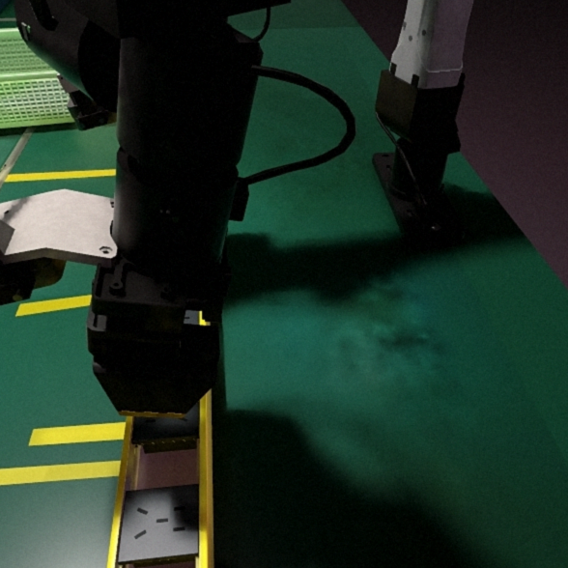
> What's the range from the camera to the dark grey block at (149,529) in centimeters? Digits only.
30.8
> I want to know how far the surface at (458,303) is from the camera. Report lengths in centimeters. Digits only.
53.3
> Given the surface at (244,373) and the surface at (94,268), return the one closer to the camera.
surface at (244,373)
